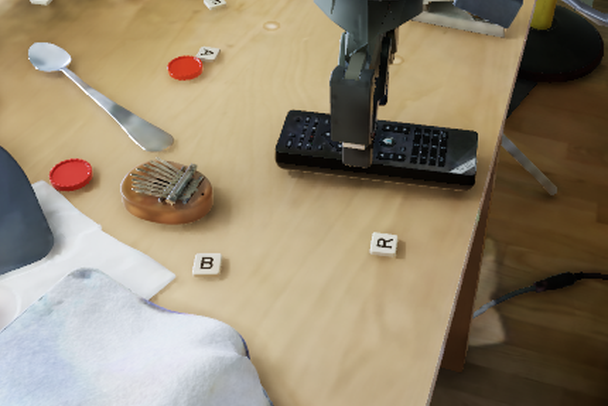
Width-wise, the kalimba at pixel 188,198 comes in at 7.0 cm.
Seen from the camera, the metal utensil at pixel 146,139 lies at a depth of 67.1 cm.
